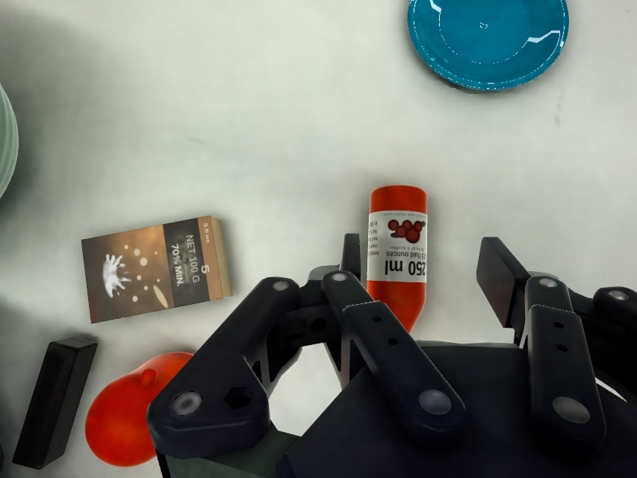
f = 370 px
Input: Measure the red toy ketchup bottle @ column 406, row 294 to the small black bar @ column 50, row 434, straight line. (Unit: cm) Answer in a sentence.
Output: My estimate is 20.7 centimetres.
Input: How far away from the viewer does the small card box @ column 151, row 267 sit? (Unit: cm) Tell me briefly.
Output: About 21.7 centimetres.
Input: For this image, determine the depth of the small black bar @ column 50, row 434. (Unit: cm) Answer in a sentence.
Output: It's about 21.3 centimetres away.
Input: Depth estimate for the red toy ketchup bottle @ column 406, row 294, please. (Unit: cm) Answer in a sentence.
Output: I'd say 19.5 centimetres.
